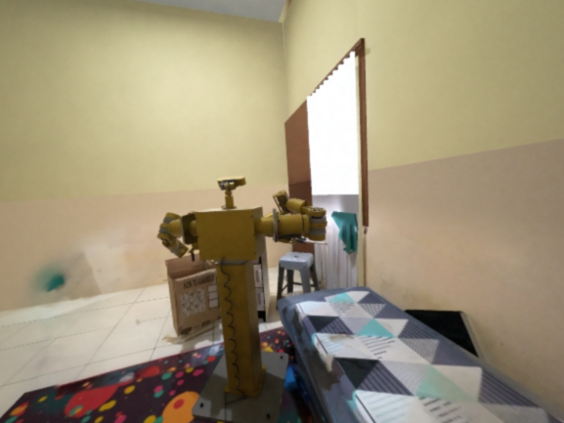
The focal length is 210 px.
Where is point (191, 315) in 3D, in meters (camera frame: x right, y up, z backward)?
(-0.751, -0.857, -1.625)

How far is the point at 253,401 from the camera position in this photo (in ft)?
3.422

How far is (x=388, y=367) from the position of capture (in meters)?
0.785

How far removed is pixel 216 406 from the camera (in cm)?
101.9

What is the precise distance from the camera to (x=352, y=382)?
732mm

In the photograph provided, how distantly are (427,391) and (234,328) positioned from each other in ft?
2.646

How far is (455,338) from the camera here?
95.0 cm

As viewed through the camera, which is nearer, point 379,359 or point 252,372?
point 379,359

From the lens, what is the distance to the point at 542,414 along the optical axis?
0.609 meters

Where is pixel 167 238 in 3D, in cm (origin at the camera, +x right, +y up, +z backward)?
(-68.1, -17.3, -118.3)

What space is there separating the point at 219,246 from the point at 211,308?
40.52 inches

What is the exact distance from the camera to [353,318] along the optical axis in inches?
42.85

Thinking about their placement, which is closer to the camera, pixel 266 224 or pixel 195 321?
pixel 266 224

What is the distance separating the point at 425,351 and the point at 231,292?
0.873 metres

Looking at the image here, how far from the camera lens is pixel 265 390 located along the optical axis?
3.606ft

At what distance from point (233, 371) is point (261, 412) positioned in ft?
0.747

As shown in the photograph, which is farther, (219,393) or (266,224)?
(219,393)
